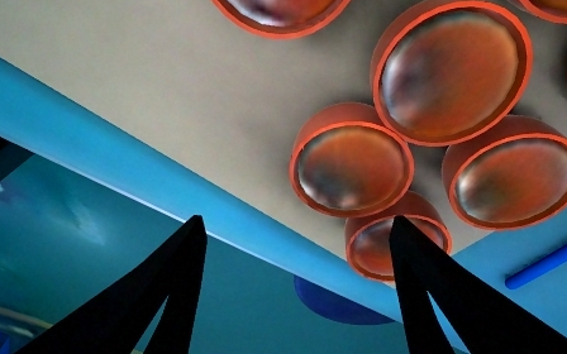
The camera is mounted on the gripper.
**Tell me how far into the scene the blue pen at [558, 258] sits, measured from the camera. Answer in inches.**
The depth is 8.5 inches.

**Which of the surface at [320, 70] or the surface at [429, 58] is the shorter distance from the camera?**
Should be the surface at [429, 58].

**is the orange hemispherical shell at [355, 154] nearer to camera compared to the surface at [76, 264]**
yes

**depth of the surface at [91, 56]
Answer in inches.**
The camera is 6.4 inches from the surface at [91, 56].

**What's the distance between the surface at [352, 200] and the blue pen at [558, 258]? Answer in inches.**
The distance is about 6.6 inches.

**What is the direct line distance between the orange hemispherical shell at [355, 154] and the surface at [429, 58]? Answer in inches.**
~1.9 inches

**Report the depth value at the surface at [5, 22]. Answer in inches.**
6.1 inches.

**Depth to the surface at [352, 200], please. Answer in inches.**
Somewhere near 6.3 inches.

